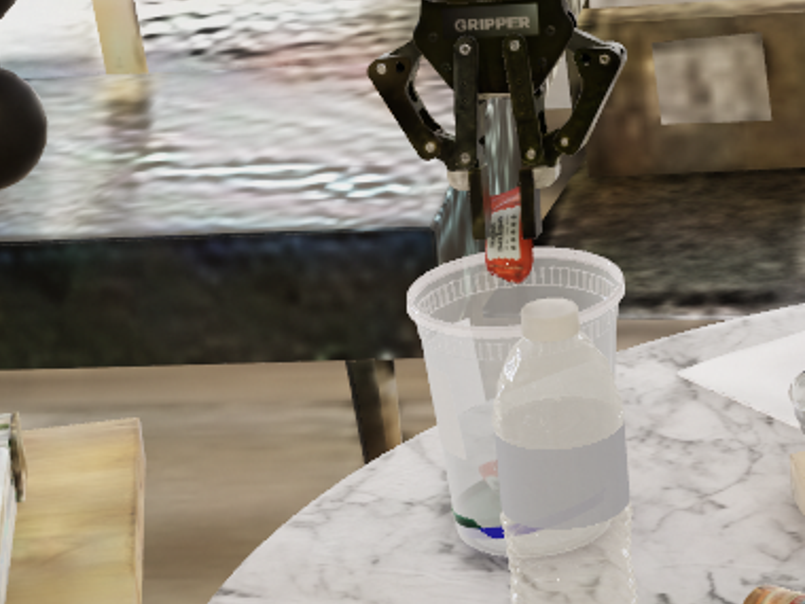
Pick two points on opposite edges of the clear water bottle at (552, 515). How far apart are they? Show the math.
Real size ≈ 6.5 cm
Endpoints: (499, 520), (632, 509)
Size in the image = √((632 - 499)² + (520 - 509)²) = 133 px
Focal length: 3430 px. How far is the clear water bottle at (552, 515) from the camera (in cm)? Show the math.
Depth = focal length · real size / size in the image = 3430 · 6.5 / 133 = 167.6 cm
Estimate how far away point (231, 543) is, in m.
3.652
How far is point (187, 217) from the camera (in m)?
3.366
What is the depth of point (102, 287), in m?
3.355
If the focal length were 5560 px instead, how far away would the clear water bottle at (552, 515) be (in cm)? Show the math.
Depth = focal length · real size / size in the image = 5560 · 6.5 / 133 = 271.7 cm
